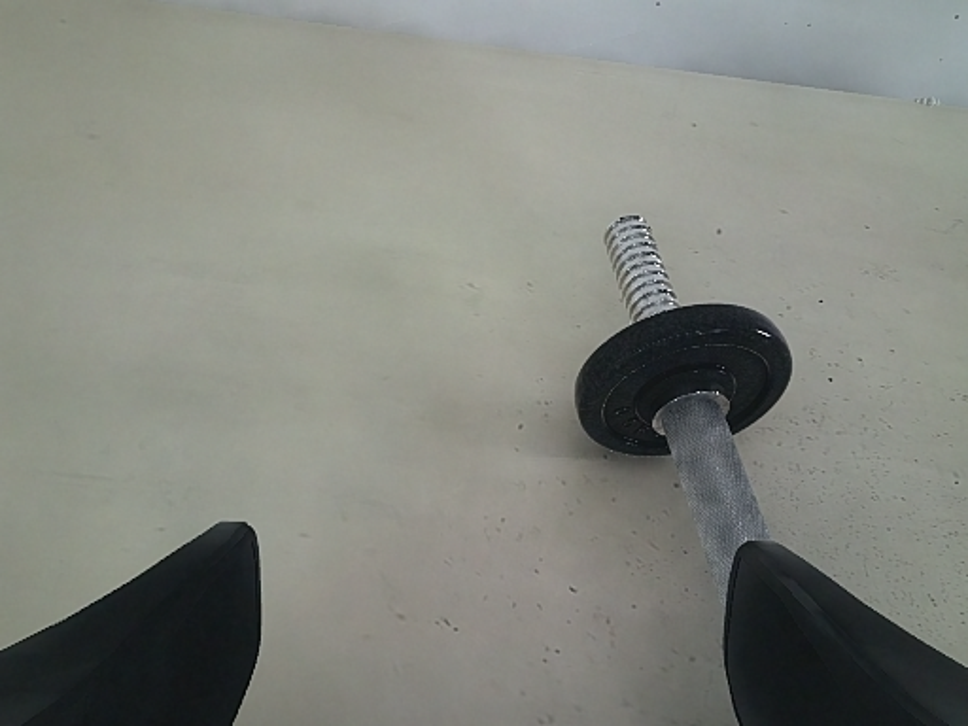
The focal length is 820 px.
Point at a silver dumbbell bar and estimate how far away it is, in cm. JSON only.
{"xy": [702, 447], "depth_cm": 33.1}
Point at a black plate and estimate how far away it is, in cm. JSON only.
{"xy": [755, 360], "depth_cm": 34.6}
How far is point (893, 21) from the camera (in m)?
0.591
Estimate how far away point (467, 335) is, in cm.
43.1
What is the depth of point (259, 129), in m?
0.518
